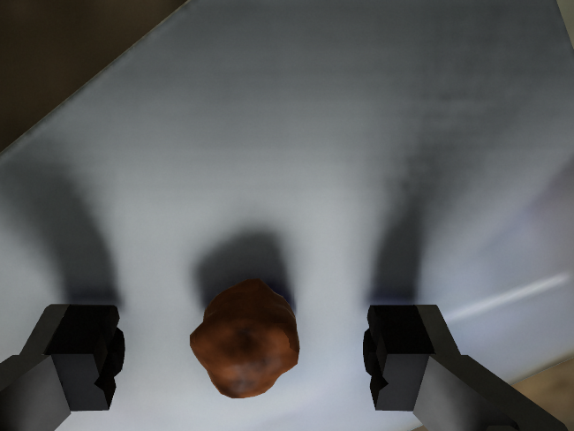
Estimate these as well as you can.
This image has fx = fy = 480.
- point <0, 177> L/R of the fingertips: left
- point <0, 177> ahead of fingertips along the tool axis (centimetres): 1.0
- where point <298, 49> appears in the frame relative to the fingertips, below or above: above
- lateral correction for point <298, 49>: right
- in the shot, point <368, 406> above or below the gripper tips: below
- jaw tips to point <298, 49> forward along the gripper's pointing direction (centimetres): 1.3
